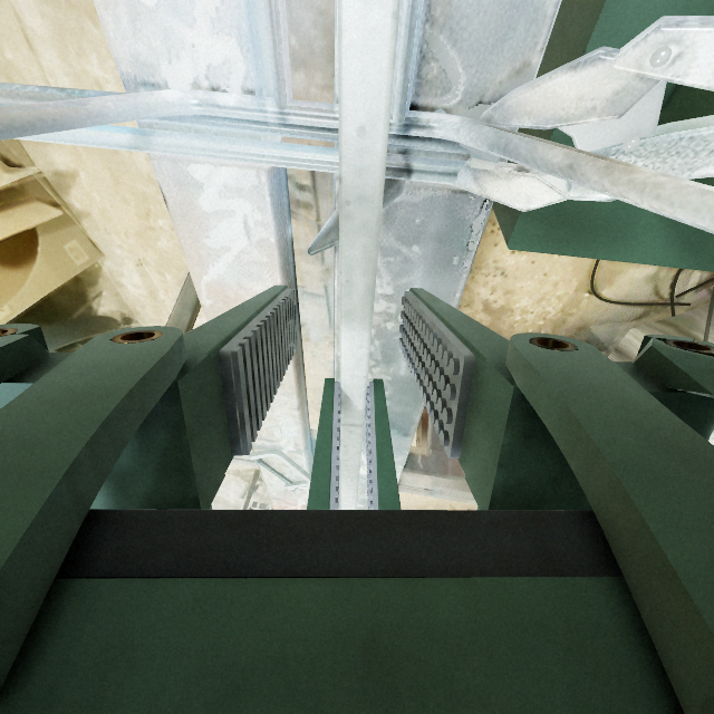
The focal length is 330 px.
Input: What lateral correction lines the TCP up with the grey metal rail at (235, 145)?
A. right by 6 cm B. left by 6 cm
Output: B
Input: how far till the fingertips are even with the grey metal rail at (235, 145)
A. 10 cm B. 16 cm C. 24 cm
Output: A
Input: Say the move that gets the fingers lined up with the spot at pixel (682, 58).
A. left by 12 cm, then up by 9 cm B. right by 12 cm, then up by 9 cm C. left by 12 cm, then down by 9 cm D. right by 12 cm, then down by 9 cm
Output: B
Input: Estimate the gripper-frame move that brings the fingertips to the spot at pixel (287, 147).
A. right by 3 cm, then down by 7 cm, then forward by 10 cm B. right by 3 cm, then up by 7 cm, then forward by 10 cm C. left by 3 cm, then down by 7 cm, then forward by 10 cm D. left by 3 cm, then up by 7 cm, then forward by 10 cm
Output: D
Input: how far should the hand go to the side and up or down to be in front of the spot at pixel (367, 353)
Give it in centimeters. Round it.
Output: right by 1 cm, then down by 2 cm
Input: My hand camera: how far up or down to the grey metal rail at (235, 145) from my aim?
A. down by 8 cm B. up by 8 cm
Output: B
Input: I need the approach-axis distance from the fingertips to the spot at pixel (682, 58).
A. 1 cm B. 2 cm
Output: B
